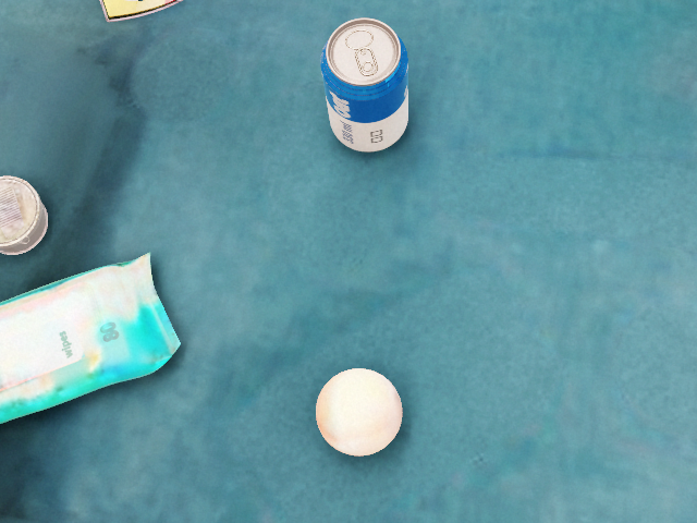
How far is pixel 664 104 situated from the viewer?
91.1cm

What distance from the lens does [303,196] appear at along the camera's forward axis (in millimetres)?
904

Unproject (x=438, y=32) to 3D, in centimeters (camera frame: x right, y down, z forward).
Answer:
(7.7, -19.5, 94.3)

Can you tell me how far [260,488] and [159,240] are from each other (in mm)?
218

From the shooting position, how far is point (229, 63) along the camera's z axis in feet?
3.101

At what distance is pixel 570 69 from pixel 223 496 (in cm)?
44.8

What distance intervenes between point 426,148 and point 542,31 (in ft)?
0.478

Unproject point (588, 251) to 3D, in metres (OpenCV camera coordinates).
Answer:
(0.190, -0.008, 0.876)

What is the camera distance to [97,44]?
958mm

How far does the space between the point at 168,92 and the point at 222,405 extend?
0.905 feet

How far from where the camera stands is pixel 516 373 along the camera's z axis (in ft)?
2.785

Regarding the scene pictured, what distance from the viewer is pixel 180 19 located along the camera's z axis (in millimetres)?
961

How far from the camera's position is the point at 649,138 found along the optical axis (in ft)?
2.960

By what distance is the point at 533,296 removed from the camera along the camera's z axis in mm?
867

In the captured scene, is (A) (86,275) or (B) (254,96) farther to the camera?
(B) (254,96)

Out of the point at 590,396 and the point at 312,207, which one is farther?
the point at 312,207
